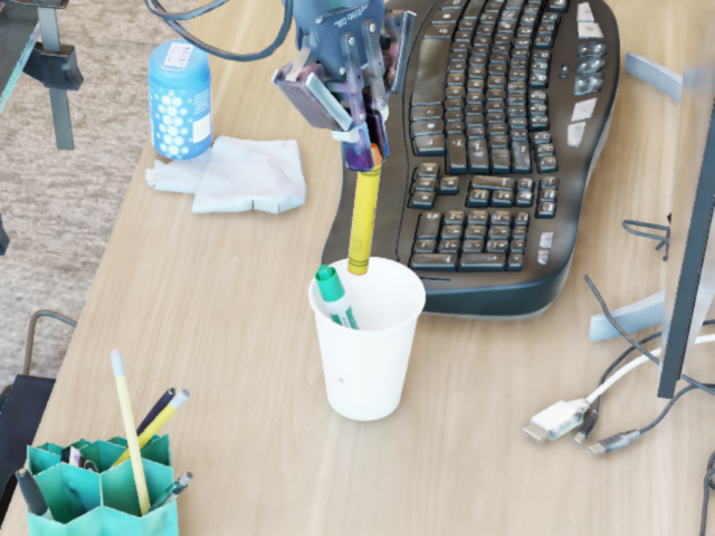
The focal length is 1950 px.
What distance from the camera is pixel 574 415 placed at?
1528 millimetres

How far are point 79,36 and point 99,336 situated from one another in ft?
5.679

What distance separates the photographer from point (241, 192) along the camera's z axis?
1.731 metres

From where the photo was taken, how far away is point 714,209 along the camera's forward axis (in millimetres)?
1328

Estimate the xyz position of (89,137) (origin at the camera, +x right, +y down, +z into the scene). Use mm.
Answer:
(-417, -203, 3041)

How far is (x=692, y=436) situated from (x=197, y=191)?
495 millimetres

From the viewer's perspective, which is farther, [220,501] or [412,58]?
[412,58]

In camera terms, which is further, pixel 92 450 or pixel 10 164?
pixel 10 164

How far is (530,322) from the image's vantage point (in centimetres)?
162.9

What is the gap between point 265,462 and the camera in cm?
149.7

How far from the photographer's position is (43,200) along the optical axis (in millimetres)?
2920

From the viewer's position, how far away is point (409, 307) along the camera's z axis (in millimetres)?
1518

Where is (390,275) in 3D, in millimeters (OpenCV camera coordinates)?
(26, 6, 1520)

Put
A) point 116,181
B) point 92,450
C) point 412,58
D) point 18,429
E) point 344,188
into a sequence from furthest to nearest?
point 116,181, point 18,429, point 412,58, point 344,188, point 92,450

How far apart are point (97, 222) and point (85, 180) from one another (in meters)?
0.105

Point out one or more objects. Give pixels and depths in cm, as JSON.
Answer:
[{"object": "cables", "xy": [712, 457], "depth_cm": 150.6}, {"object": "blue gum bottle", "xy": [191, 130], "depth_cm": 175.8}, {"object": "cloth", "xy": [218, 176], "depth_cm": 174.9}, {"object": "yellow marker", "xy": [359, 260], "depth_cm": 145.0}]

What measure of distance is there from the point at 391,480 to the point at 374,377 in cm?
7.9

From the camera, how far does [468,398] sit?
5.111 feet
